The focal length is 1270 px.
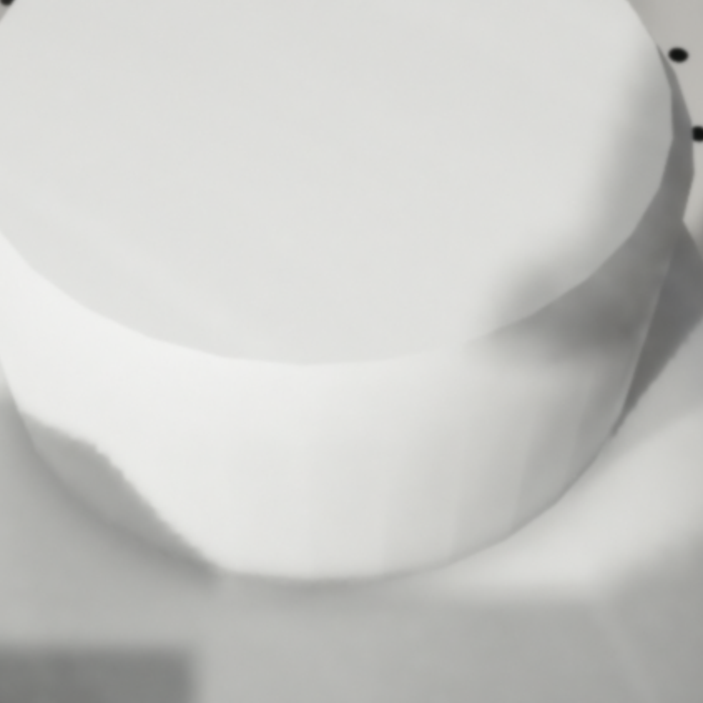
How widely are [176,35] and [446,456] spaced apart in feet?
0.09

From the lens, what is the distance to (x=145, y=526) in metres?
0.07

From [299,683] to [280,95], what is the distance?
0.03 metres

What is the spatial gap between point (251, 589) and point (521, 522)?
0.048 ft

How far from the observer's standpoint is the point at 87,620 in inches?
2.54

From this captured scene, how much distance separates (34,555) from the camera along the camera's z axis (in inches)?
2.66

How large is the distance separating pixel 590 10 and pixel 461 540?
0.03 metres

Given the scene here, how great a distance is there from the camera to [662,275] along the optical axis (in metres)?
0.06

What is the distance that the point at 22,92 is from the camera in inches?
2.52

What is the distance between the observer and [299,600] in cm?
6.6

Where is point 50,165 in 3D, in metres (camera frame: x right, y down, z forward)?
(-0.014, -0.009, 0.061)

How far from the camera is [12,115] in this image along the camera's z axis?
63mm

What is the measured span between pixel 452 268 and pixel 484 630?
0.02m

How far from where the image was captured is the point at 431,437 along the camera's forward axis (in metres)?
0.06

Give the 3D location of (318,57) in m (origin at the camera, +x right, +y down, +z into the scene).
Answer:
(-0.002, -0.015, 0.065)

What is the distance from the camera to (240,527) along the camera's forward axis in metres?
0.06

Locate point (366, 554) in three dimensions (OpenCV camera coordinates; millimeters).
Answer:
(1, 10, 64)
